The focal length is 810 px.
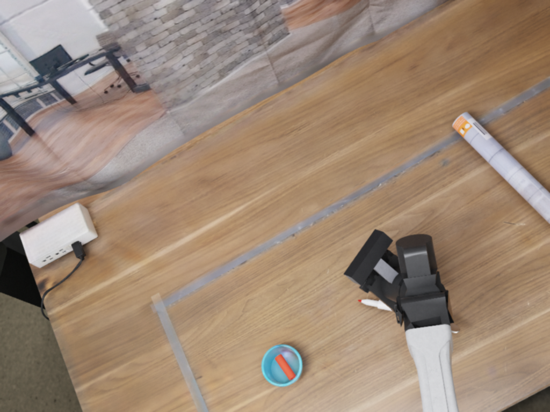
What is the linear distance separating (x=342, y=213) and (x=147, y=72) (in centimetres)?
45.1

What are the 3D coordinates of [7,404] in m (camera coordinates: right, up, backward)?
(-0.834, -0.620, -2.532)

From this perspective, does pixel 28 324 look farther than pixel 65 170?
Yes

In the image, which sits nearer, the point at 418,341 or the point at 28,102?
the point at 418,341

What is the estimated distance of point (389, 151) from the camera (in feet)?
5.164

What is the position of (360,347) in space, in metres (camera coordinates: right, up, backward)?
(0.154, -0.256, -1.471)

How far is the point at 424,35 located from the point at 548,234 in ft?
1.546

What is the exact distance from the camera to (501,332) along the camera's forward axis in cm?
142.4

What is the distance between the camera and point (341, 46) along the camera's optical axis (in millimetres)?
1675

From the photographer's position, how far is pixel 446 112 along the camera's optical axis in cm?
157.2

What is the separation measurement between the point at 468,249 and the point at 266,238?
1.249ft

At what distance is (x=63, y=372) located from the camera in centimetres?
252.2

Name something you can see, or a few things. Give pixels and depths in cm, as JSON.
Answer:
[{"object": "long cylindrical roll", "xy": [542, 200], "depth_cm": 144.0}, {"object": "white box", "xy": [74, 227], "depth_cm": 162.6}]

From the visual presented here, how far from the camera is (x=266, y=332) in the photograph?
1.519m

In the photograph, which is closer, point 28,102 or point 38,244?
point 28,102

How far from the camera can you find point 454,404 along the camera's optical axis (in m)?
1.103

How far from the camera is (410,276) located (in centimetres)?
123.8

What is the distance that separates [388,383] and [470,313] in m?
0.192
